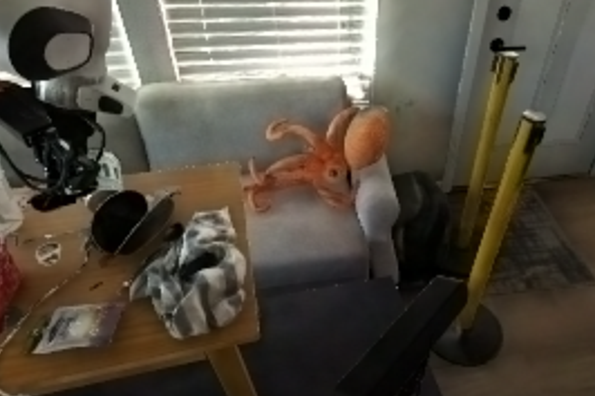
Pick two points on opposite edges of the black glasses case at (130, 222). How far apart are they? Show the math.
Real size ~ 13.9 cm
Endpoints: (90, 222), (167, 222)
Apparent size = 167 - 90 = 77 px
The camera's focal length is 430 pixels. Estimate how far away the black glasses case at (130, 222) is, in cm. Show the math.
Distance = focal length * real size / apparent size = 430 * 13.9 / 77 = 77.6 cm
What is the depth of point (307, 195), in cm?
179.8
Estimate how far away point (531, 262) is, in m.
2.081
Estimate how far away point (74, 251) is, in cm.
78.5
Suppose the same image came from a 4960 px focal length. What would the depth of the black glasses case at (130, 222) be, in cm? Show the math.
Distance = focal length * real size / apparent size = 4960 * 13.9 / 77 = 895.4 cm
